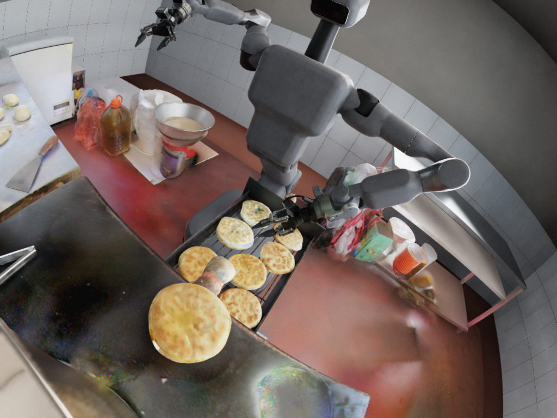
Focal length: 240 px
camera depth of the round metal container at (x=206, y=120) = 66 in.
the red plastic bag at (x=82, y=130) depth = 61 in.
deeper object, point (x=119, y=229) vs the golden pie at (x=177, y=308) = Point (x=119, y=229).
point (x=393, y=116) camera distance = 24 in.
camera-nearest of the big oil bottle at (x=117, y=140) and point (x=185, y=270) = Point (x=185, y=270).
straight-line distance point (x=185, y=270) to the red plastic bag at (x=82, y=130) = 77 in.
point (x=388, y=176) z-depth = 25 in.
point (x=285, y=224) camera distance = 30 in.
